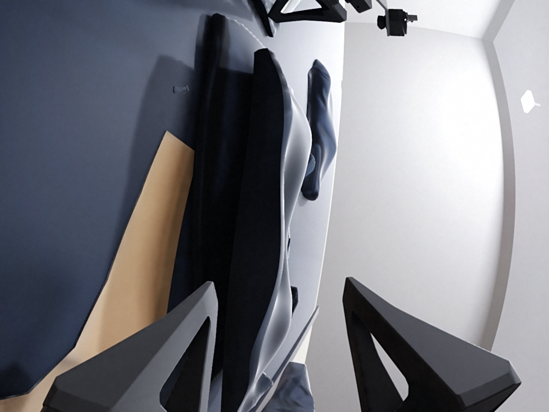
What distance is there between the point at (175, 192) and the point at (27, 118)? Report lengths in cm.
about 10 cm
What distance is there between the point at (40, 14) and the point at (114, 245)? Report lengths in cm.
about 11 cm
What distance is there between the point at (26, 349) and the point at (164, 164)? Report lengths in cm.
about 12 cm
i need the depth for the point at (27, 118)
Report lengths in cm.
about 7 cm
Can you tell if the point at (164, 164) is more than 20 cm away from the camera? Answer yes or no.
no
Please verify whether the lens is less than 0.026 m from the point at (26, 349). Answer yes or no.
no
